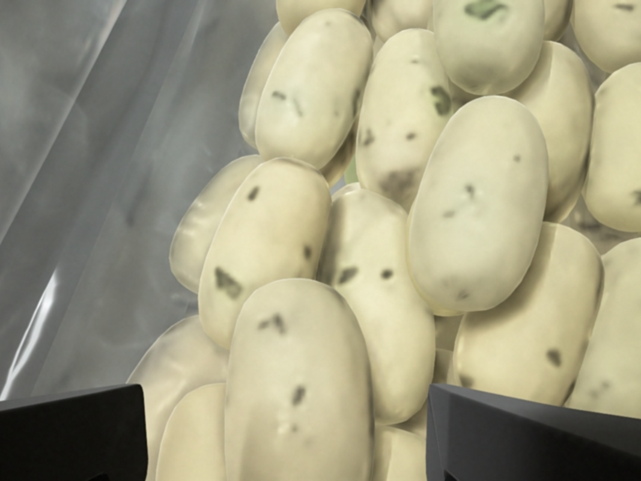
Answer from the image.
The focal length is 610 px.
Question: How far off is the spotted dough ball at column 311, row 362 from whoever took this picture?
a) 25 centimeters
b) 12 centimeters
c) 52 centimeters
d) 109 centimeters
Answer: b) 12 centimeters

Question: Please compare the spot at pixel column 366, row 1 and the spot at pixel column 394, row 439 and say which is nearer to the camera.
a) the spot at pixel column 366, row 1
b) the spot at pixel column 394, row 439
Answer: b) the spot at pixel column 394, row 439

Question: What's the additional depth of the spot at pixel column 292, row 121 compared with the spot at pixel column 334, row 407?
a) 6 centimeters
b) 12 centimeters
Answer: a) 6 centimeters

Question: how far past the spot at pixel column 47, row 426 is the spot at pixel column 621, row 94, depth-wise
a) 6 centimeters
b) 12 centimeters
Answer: b) 12 centimeters

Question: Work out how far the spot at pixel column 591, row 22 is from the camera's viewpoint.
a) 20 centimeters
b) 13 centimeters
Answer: a) 20 centimeters

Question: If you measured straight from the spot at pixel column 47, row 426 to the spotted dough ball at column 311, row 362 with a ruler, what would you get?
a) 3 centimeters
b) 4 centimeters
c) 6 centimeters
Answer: c) 6 centimeters

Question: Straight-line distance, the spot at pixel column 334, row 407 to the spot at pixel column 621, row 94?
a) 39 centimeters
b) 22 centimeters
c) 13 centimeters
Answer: c) 13 centimeters

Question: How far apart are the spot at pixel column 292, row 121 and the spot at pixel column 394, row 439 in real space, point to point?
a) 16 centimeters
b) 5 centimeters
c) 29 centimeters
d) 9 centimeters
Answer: d) 9 centimeters

